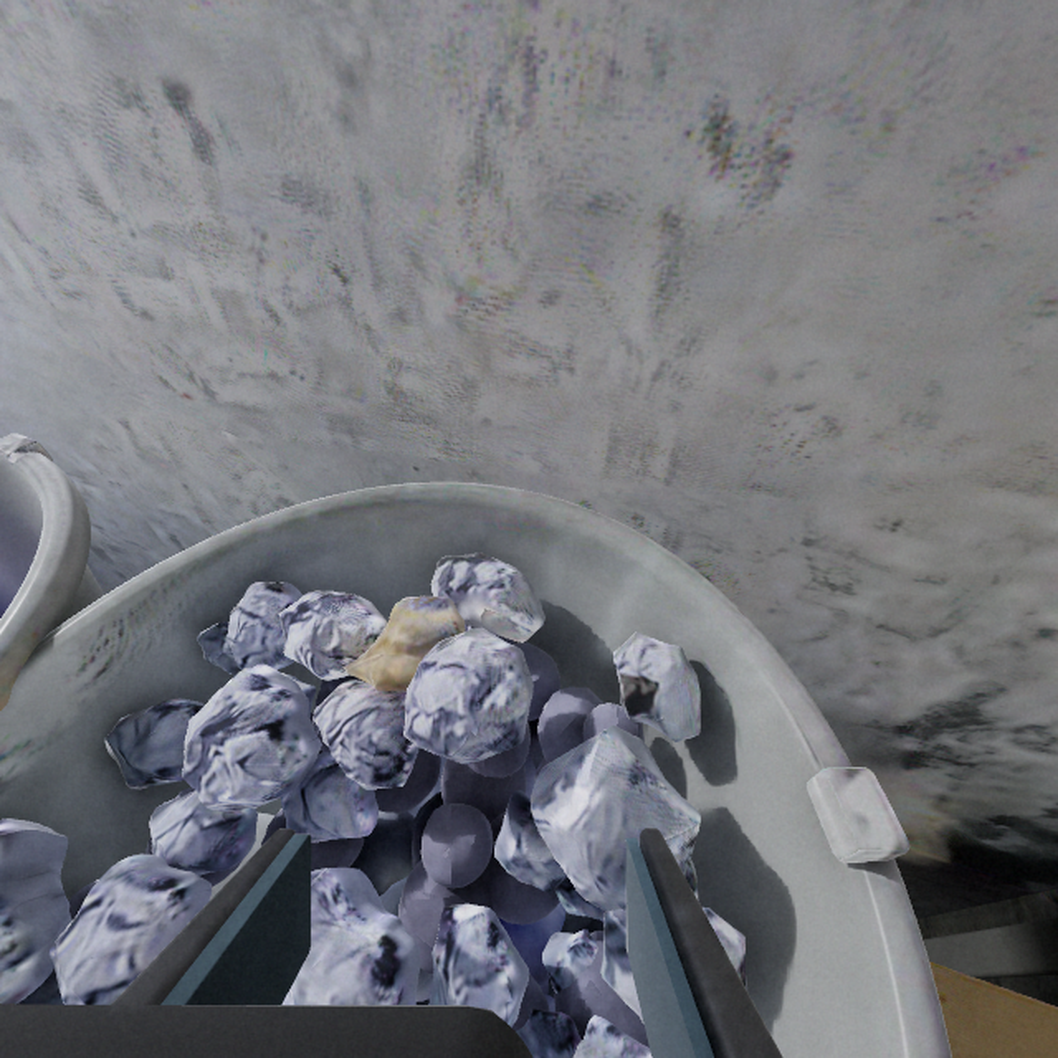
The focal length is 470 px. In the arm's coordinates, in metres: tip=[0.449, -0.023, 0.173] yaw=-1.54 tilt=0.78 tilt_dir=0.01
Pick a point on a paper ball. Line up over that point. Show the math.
Paper ball: at (445, 716)
Where the gripper would land: (489, 937)
Gap right in the picture ≈ -0.013 m
Gap up in the picture ≈ 0.046 m
Picture right, in the arm's axes = (cos(yaw), sin(yaw)) = (cos(-1.54), sin(-1.54)) = (0.031, -1.000)
Picture up, in the arm's axes = (-sin(yaw), cos(yaw)) = (1.000, 0.031)
Move = gap right × picture right + gap up × picture up = -0.013 × (0.031, -1.000) + 0.046 × (1.000, 0.031) = (0.046, 0.014) m
Target = tip + move = (0.449, -0.023) + (0.046, 0.014) = (0.495, -0.009) m
Length of the move = √(0.046² + 0.014²) = 0.048 m
Lined up already (within 0.02 m)? 0.048 ≥ 0.02, so no
